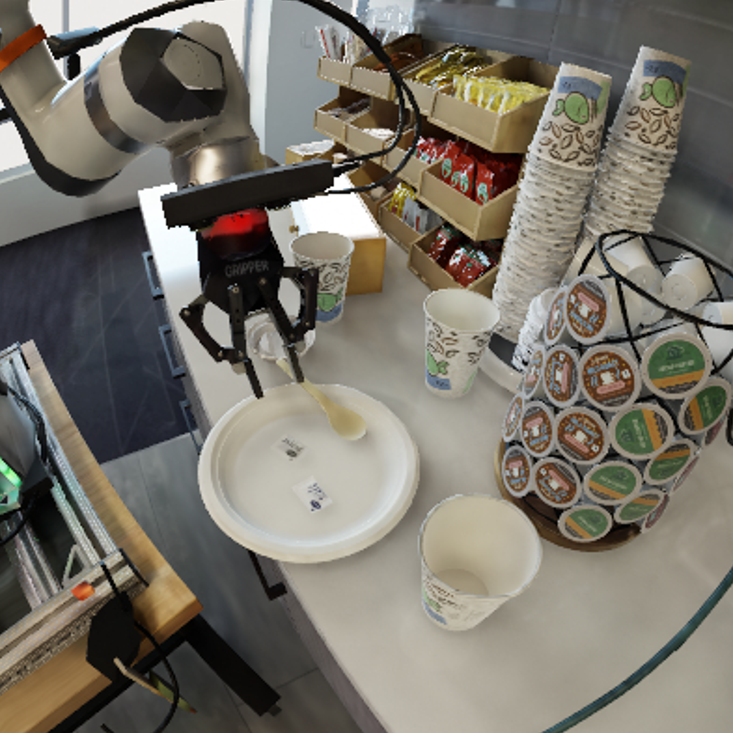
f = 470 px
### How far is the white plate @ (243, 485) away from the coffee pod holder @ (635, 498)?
37.3 cm

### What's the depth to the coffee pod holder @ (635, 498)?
Around 34.8 cm.

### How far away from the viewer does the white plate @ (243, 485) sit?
Roughly 46.8 cm from the viewpoint.

